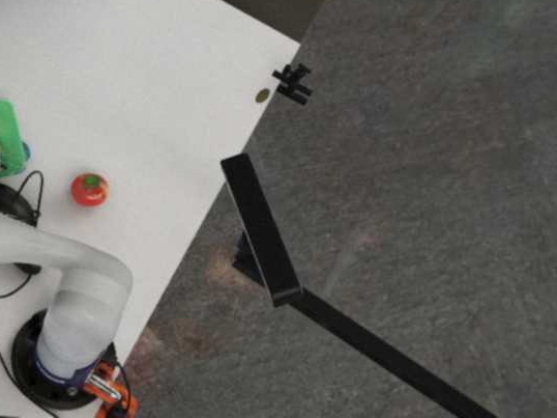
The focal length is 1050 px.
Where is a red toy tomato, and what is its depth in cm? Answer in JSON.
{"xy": [86, 188], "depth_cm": 168.6}
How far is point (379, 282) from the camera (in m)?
2.601
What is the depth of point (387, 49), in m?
2.902
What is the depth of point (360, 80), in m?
2.841
